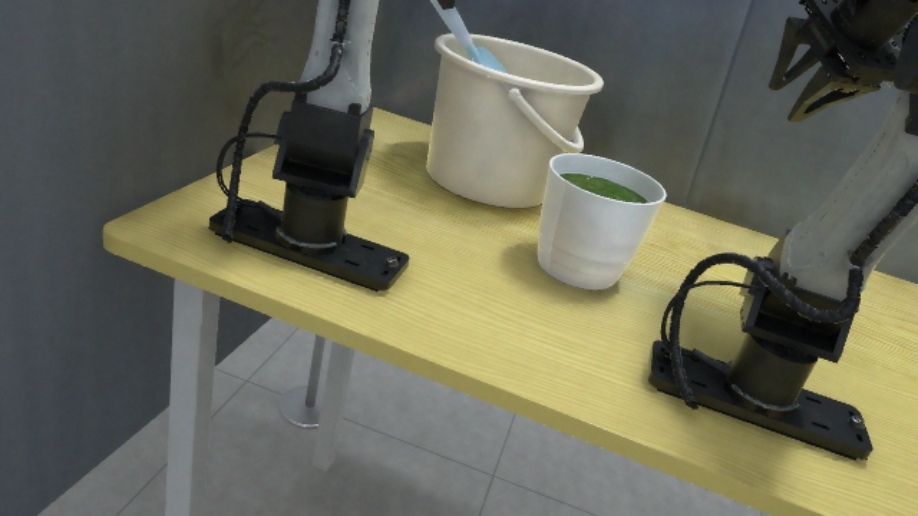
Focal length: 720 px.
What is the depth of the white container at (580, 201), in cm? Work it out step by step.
Physical size ≈ 11.6 cm
Edges: (543, 198), (639, 246)
Apparent size = √((639 - 543)² + (246 - 198)²) = 107 px
Depth = focal length × physical size / apparent size = 720 × 11.6 / 107 = 78.1 cm
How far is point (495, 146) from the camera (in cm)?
90.0
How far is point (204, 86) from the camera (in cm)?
78.6
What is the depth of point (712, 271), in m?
0.922
